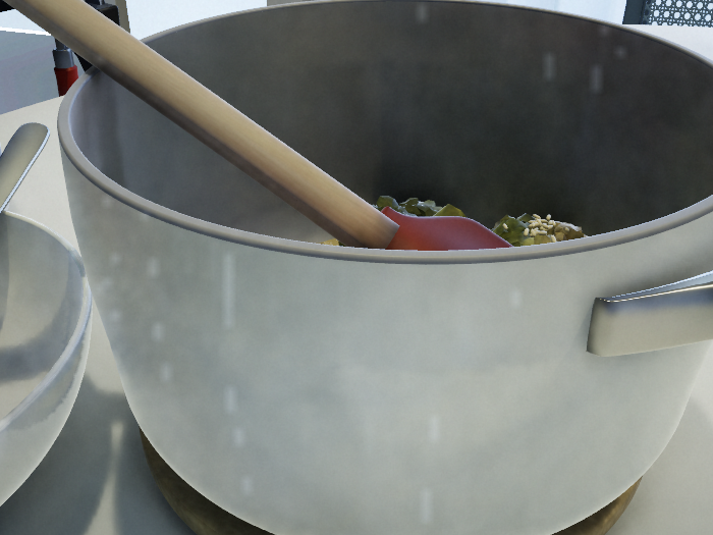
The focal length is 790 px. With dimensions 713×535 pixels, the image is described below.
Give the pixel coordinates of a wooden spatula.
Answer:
[51, 2]

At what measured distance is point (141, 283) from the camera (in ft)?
0.590

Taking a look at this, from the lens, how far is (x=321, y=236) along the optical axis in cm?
35.5

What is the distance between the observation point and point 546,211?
33.5cm

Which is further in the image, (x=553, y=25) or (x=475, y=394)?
(x=553, y=25)

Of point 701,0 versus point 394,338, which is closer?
point 394,338

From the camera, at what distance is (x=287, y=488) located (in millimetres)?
194

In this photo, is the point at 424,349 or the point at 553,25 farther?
the point at 553,25

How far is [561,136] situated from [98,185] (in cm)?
20.2

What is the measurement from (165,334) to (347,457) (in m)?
0.051

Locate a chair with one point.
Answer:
(642,6)

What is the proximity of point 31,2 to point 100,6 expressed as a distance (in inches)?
15.71

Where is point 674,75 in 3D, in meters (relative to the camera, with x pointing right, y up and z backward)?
(0.107, 0.064, -0.265)

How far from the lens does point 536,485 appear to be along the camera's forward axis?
19.1cm

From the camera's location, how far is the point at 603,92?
297mm

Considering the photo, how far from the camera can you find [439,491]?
18.6 centimetres

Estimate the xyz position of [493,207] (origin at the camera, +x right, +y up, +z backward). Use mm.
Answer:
(61, 27, -349)

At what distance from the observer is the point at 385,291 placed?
0.154m

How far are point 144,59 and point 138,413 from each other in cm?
10.6
